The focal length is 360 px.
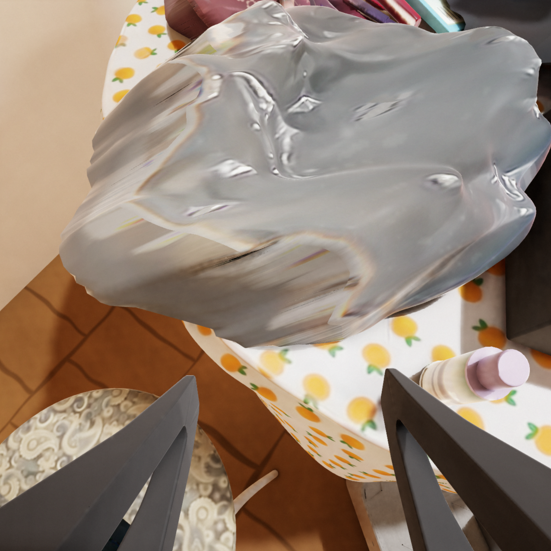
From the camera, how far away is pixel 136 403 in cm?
54.3

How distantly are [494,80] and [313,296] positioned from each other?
0.552 ft

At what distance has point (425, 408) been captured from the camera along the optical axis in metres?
0.08

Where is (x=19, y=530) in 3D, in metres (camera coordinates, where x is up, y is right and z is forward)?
(-0.036, -0.036, 0.050)

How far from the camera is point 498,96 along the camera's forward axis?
210 mm

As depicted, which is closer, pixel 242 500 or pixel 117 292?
pixel 117 292

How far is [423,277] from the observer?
206 millimetres

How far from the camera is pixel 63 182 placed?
1.05 meters

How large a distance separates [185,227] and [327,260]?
81 mm

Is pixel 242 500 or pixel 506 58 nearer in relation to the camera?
pixel 506 58

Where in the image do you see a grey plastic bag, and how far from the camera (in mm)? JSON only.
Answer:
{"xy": [360, 198], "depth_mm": 183}

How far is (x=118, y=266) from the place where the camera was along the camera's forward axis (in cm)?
23.0

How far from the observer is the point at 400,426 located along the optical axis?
0.10 metres

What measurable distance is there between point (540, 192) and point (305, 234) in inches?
7.06

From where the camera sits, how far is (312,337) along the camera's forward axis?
0.752ft

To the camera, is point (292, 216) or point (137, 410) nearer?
point (292, 216)

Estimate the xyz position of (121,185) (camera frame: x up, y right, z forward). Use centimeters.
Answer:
(6.4, -11.0, 25.5)

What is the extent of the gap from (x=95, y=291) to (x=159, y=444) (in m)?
0.20
